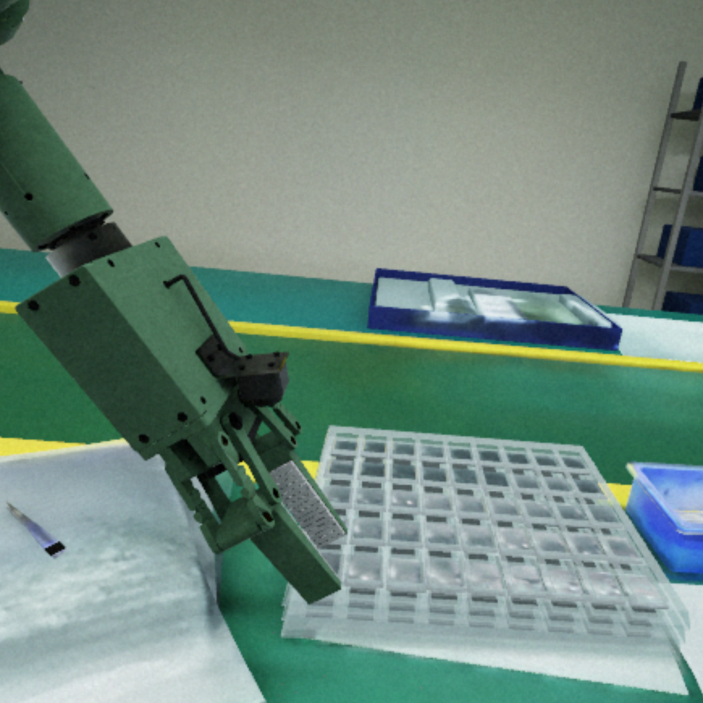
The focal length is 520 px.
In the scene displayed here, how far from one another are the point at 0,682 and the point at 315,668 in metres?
0.164

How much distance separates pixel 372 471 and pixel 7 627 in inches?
10.58

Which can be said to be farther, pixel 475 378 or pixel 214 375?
pixel 475 378

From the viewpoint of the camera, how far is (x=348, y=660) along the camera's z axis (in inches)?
13.88

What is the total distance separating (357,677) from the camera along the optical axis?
34.1cm

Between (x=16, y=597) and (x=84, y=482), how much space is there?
11.3cm

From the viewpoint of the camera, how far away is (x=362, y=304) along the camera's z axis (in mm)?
1134

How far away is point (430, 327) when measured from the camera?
38.19 inches

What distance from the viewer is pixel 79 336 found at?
0.259m

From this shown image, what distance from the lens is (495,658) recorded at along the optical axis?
1.149 ft

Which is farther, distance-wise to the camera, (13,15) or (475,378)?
(475,378)

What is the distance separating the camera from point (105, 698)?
0.285 m

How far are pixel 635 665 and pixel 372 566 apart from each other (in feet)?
0.622

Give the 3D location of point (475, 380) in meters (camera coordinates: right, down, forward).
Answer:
(0.204, 0.044, 0.799)

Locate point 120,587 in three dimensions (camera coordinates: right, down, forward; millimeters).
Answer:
(-132, 140, 342)

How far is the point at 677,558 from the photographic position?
41.8 cm

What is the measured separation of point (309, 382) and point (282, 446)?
411 mm

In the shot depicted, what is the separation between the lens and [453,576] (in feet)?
1.209

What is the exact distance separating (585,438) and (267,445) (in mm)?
459

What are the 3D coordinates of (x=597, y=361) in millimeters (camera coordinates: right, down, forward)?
(457, 17, 906)
